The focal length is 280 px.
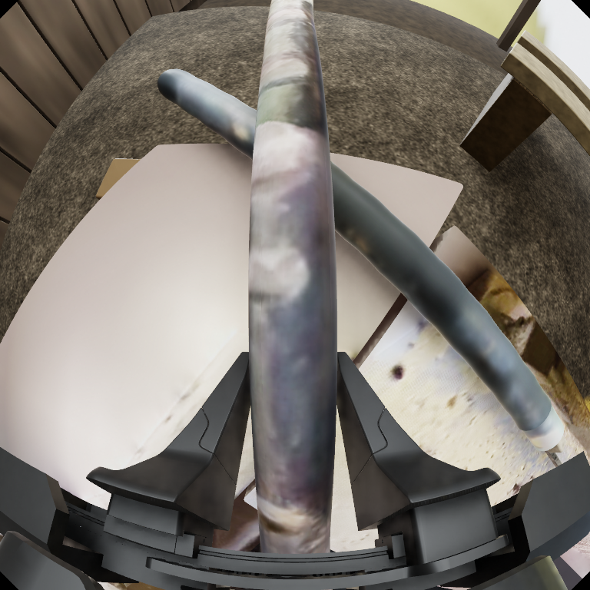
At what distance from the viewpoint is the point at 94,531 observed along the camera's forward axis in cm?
4.7

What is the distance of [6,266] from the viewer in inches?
21.99

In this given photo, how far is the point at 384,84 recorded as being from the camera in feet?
2.168

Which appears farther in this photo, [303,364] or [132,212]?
[132,212]

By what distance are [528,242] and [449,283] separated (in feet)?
2.330

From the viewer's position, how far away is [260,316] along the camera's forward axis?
99mm

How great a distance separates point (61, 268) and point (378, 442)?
0.307 m

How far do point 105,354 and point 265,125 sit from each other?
0.221 meters

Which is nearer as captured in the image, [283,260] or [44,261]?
[283,260]

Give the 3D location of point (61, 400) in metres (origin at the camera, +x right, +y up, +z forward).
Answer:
(-0.231, -0.105, 0.193)

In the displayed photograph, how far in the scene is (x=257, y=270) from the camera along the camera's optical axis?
10.2 cm

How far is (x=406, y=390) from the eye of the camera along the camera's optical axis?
0.200 metres

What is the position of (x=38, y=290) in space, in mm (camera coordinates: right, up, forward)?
(-276, 5, 209)

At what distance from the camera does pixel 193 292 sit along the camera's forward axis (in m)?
0.212

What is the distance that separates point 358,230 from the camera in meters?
0.185

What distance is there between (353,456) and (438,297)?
0.425ft

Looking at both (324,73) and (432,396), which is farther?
(324,73)

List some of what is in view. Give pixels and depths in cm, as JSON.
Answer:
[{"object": "mottled wooden bar", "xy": [303, 362], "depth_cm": 9.3}, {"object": "long dark tool handle", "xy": [409, 273], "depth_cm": 17.9}]
